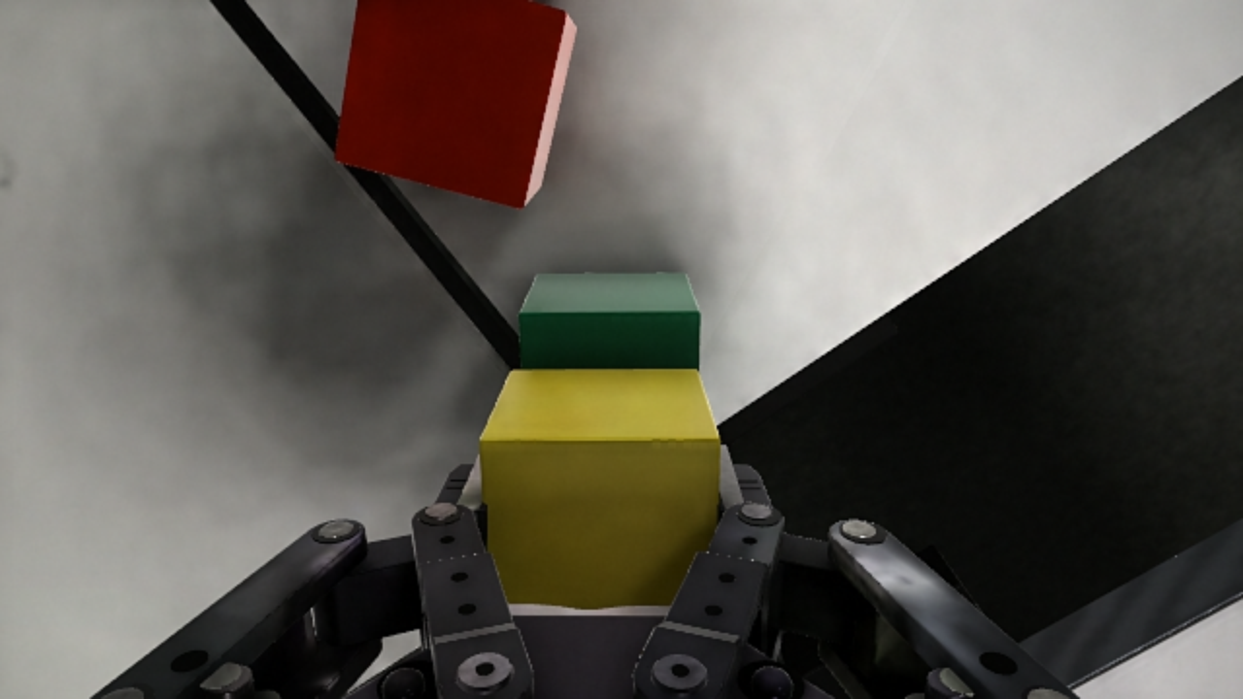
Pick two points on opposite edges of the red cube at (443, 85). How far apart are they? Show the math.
Real size ≈ 5.4 cm
Opposite edges: (347, 64), (557, 112)
Apparent size = √((557 - 347)² + (112 - 64)²) = 215 px
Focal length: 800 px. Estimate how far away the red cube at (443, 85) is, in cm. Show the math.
Distance from the camera = focal length × real size / apparent size = 800 × 5.4 / 215 = 20.1 cm
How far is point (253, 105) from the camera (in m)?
0.246
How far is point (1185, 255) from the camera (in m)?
1.006
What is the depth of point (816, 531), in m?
1.127
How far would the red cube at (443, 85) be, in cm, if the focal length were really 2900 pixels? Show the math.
Distance from the camera = focal length × real size / apparent size = 2900 × 5.4 / 215 = 72.8 cm
